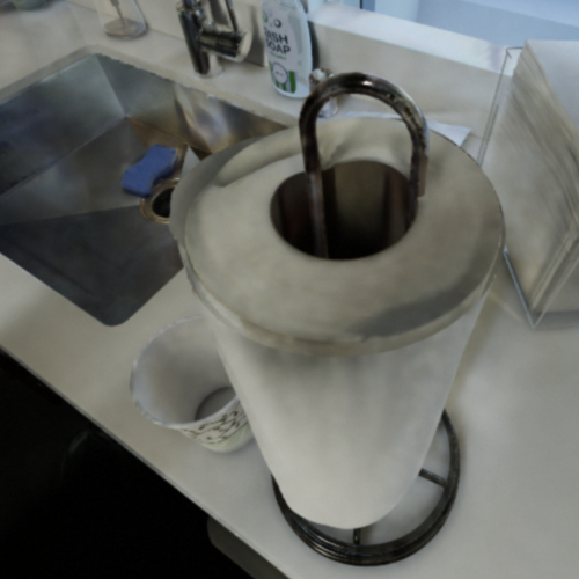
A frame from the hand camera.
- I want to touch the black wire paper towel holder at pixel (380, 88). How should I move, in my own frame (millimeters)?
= 9 right, 68 up, 53 forward
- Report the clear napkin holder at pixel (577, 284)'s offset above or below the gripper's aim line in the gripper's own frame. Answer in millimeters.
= 24 down
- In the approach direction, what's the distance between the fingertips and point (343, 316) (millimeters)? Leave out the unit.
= 44
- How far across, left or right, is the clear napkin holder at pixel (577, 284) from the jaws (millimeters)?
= 210 right
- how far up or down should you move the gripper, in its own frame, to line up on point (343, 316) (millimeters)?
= 13 up
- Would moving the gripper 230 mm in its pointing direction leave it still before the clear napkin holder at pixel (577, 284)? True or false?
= True
